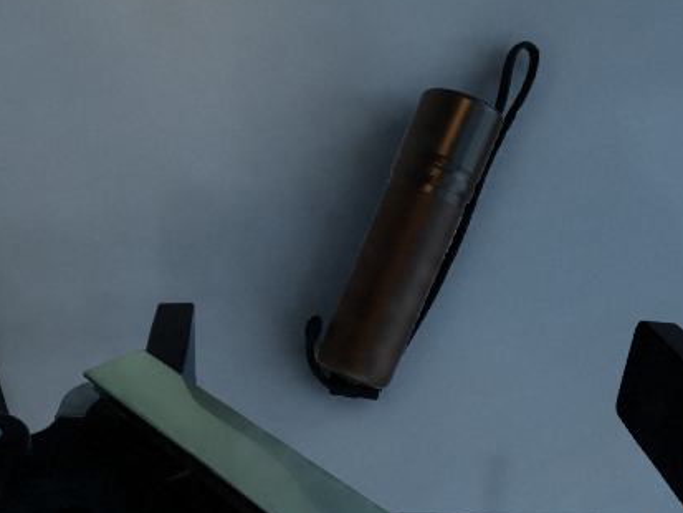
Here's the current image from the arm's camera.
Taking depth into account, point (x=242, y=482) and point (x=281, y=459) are 6 mm apart.
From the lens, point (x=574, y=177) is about 282 mm away.
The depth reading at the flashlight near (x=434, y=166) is 247 mm.
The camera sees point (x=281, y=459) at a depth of 91 mm.
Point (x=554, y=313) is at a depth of 281 mm.
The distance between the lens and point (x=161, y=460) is 100 mm.
